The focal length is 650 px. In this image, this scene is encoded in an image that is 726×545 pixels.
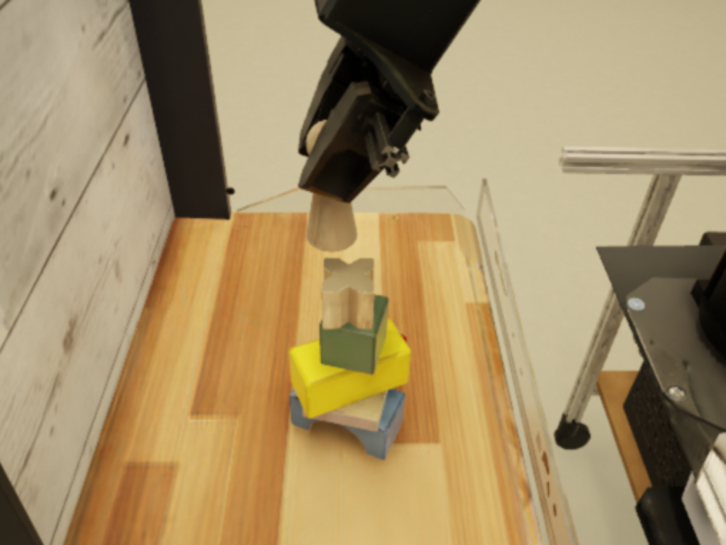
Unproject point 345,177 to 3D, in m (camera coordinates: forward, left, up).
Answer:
(0.263, 0.007, 0.038)

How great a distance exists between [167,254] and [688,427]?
0.377 m

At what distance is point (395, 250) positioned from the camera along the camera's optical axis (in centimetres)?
51.5

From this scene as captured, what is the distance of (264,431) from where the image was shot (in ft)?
1.285

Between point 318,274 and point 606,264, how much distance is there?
212 millimetres

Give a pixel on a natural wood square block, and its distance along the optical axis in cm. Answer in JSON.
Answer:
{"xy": [364, 418], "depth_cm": 35.3}

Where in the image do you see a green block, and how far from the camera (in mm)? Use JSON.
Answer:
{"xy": [351, 355], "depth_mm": 330}

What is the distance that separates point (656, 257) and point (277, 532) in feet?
1.072

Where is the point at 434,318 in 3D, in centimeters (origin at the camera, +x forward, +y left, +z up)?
(46.1, -5.1, -3.3)

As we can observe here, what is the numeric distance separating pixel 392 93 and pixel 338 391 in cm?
17.2

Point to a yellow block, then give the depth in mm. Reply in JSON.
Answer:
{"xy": [318, 393], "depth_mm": 339}

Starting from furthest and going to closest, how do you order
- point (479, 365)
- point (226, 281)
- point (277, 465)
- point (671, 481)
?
1. point (671, 481)
2. point (226, 281)
3. point (479, 365)
4. point (277, 465)

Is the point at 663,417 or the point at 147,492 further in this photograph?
the point at 663,417

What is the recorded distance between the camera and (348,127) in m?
0.237

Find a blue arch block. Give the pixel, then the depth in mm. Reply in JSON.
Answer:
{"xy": [395, 403], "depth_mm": 373}

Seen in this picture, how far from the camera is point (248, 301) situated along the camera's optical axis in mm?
470

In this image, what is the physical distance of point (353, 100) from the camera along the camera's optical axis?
9.15 inches

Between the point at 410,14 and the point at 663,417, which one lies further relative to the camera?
the point at 663,417

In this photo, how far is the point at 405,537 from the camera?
1.134 feet

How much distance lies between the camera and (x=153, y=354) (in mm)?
433

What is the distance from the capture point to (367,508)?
35.7cm
